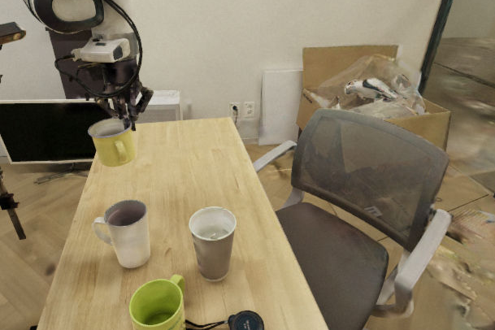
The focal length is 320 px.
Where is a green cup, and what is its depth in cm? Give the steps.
Location: (167, 324)
Endpoints: (130, 318), (184, 316)
Size in the image = √((184 − 130)² + (318 − 316)²) = 54 px
Physical size ≈ 8.5 cm
Distance = focal length × physical size ÷ size in the image = 320 × 8.5 ÷ 54 = 50.4 cm
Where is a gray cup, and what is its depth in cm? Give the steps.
Location: (212, 267)
Endpoints: (204, 278), (215, 206)
Size in the image = √((215 − 204)² + (278 − 206)²) = 73 px
Physical size ≈ 14.9 cm
Distance = focal length × physical size ÷ size in the image = 320 × 14.9 ÷ 73 = 65.3 cm
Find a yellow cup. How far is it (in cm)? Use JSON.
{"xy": [107, 141], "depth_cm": 71.5}
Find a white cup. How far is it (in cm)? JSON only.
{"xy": [128, 236], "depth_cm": 64.0}
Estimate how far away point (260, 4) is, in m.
2.077
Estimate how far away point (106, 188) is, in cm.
93.3
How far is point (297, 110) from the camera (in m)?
2.456
